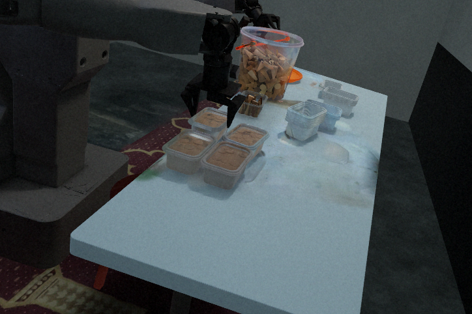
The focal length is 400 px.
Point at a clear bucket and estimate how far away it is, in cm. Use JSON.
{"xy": [285, 54], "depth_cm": 121.1}
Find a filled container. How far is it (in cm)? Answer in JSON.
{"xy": [221, 163], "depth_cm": 76.1}
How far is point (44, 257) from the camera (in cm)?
128.5
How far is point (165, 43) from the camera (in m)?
0.772
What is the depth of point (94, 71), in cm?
136.3
